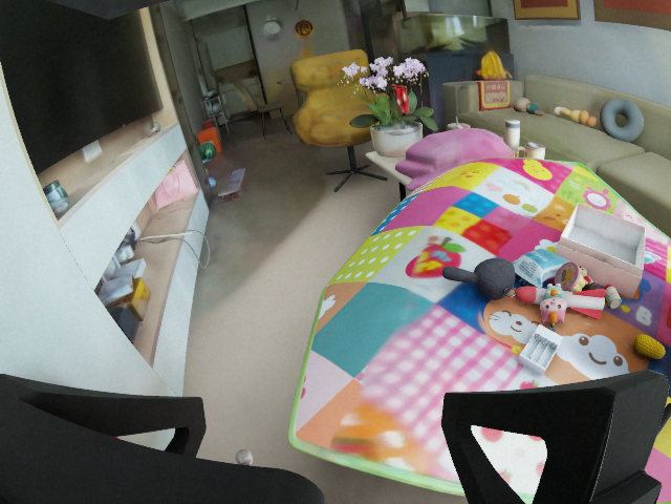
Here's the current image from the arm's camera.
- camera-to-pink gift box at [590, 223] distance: 60.5 centimeters.
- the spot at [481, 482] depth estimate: 6.9 centimeters.
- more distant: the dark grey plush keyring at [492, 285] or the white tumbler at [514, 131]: The white tumbler.
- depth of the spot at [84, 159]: 99.0 centimeters.
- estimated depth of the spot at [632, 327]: 38.1 centimeters.
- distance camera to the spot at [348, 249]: 164.9 centimeters.
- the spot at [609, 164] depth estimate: 106.9 centimeters.
